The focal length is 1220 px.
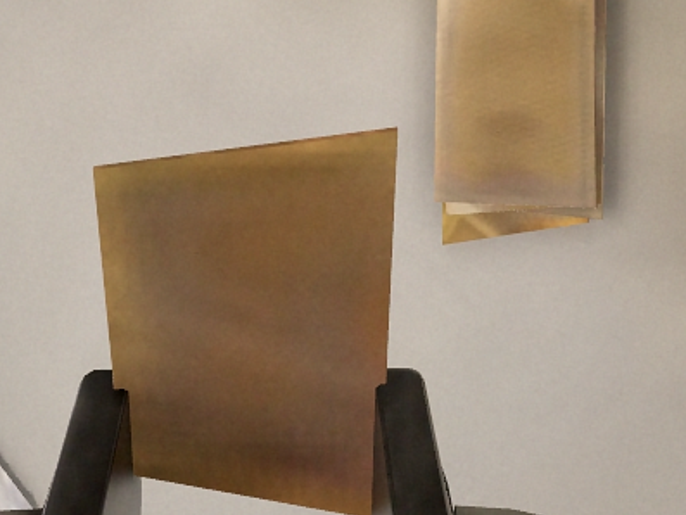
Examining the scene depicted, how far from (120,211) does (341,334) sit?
2.9 centimetres

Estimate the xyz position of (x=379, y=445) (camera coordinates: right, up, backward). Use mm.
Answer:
(4, -21, -138)

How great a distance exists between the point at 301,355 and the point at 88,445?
0.026 metres

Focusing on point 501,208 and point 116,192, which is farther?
point 501,208

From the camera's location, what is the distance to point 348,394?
14.4 centimetres

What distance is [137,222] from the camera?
134 millimetres

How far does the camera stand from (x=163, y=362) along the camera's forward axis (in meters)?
0.141

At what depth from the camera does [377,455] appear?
141mm

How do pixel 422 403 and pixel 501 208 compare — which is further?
pixel 501 208

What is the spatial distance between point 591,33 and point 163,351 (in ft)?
0.577

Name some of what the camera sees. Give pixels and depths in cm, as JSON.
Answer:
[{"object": "tan rectangular card", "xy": [234, 267], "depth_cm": 13.7}]

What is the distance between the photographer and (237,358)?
0.464 feet

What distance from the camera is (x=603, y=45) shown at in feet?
0.940

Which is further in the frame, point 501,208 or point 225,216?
point 501,208

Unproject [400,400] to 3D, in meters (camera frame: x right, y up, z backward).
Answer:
(0.007, -0.016, -0.141)

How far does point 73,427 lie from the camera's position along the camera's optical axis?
135mm

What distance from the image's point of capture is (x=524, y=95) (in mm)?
294
